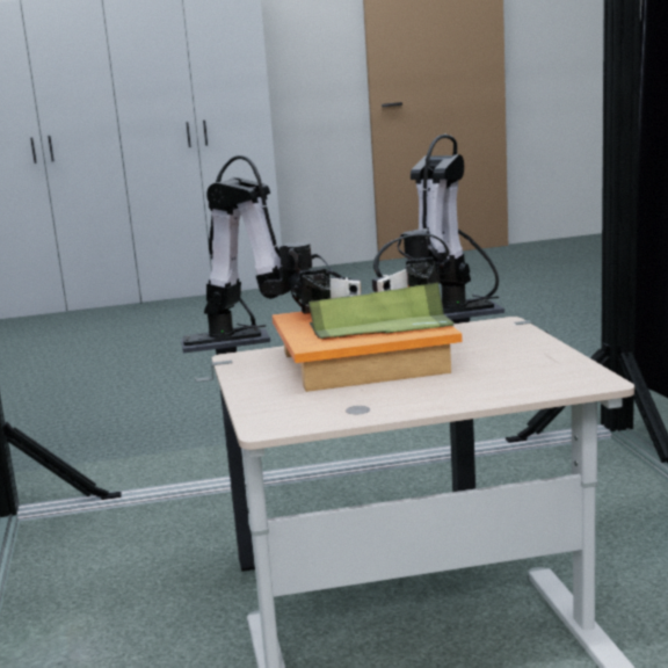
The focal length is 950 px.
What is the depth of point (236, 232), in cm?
234.0
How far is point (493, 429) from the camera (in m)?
3.393
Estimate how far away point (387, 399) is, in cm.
193.0
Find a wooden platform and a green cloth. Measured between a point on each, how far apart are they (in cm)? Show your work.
Wooden platform: pixel (418, 349), depth ~ 202.5 cm
Green cloth: pixel (392, 309), depth ~ 212.9 cm
Offset across the image ~ 9.8 cm
Depth offset = 212.9 - 202.5 = 10.4 cm
Distance = sqrt(offset across the image**2 + depth offset**2) = sqrt(9.8**2 + 10.4**2) = 14.3 cm
